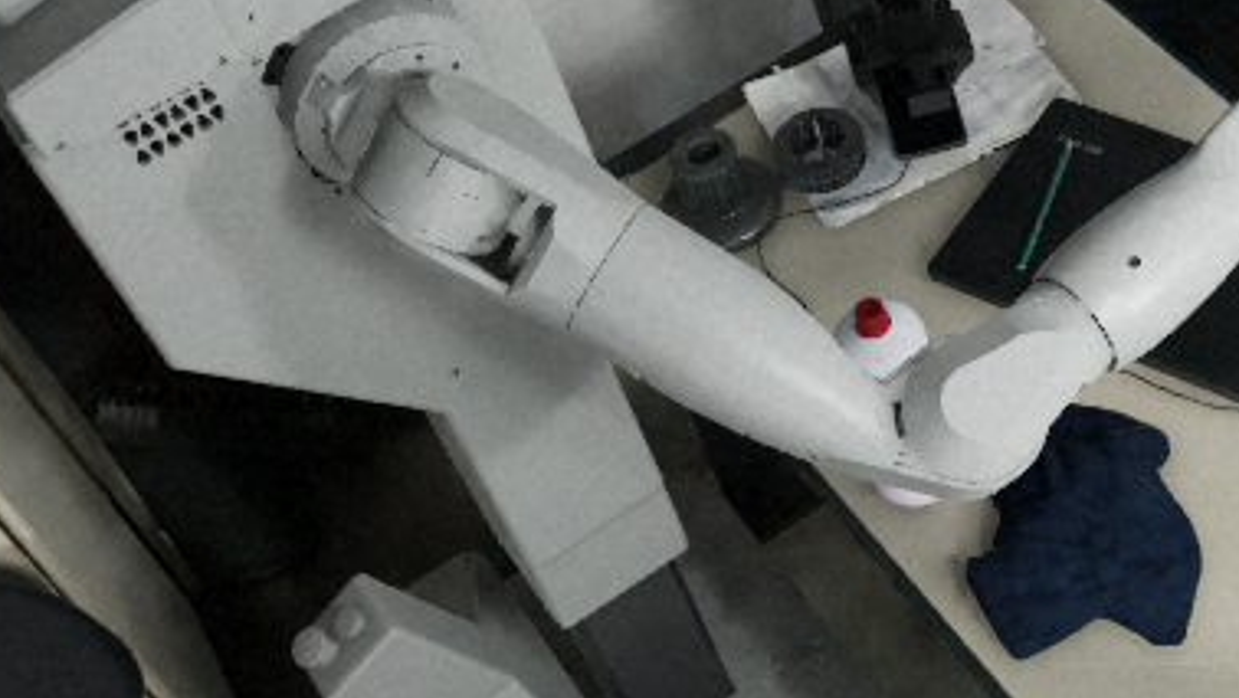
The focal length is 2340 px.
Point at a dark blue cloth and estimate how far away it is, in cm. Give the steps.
Position in the image: (1063, 578)
Edges: (993, 537), (1187, 517)
Size in pixels = √((1187 - 993)² + (537 - 517)²) = 195 px
Physical size ≈ 17.5 cm
Distance from the camera = focal length · physical size / size in pixels = 2340 · 17.5 / 195 = 210.0 cm
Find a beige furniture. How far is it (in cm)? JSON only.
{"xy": [67, 509], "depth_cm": 256.5}
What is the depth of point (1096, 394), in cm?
221.9
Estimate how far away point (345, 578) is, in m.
3.149
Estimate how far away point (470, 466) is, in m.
2.149
